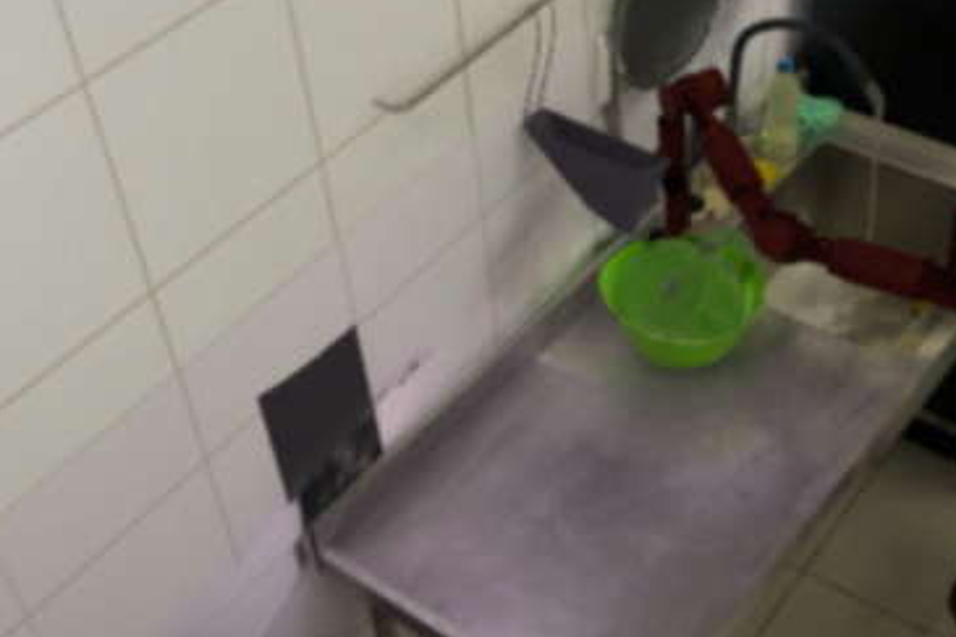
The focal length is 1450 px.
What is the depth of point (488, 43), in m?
2.063
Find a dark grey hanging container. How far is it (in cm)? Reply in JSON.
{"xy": [619, 169], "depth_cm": 219.0}
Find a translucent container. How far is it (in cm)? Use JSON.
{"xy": [726, 300], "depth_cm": 244.0}
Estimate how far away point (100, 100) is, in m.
1.585
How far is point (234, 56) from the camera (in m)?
1.728
